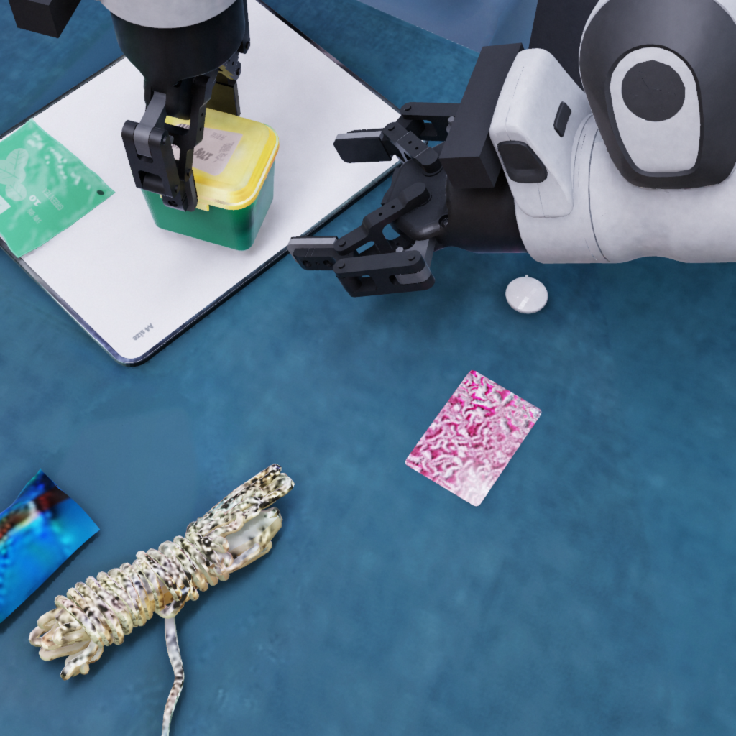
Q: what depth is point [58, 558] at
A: Around 75.7 centimetres.
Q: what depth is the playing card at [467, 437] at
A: Around 81.6 centimetres.
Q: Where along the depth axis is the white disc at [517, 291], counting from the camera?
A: Around 86.3 centimetres.
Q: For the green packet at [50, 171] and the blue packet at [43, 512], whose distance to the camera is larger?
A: The green packet.
